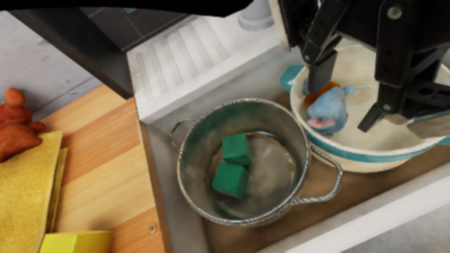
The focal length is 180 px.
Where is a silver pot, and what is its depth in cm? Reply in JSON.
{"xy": [279, 194], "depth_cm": 20.1}
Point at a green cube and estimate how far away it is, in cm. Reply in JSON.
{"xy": [234, 181], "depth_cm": 19.4}
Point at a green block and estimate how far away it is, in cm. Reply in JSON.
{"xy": [239, 147], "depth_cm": 21.4}
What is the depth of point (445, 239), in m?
0.49
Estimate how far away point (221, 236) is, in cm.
19.9
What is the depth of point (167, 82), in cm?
19.8
